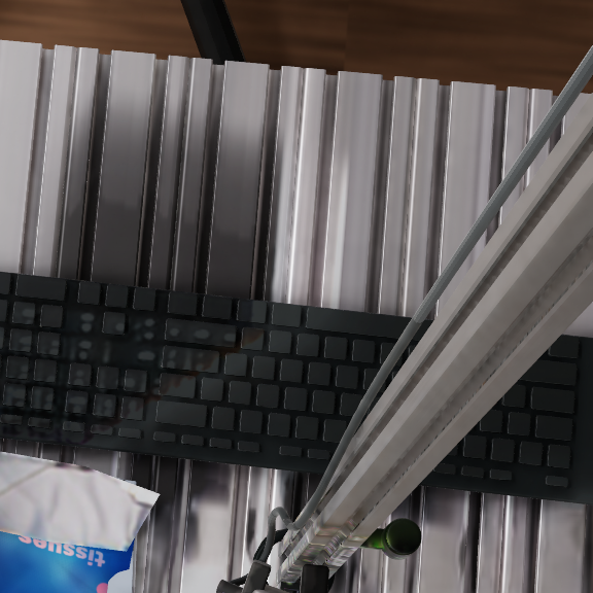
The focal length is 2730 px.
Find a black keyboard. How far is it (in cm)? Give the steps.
Pixel: (61, 347)
Edge pixels: (165, 456), (183, 291)
Size in pixels = √((183 - 165)² + (456 - 291)²) = 166 px
True size ≈ 11.4 cm
Distance = focal length · true size / size in pixels = 2730 · 11.4 / 166 = 187.5 cm
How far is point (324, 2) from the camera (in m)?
2.713
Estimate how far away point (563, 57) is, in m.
2.703
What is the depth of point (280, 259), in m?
1.892
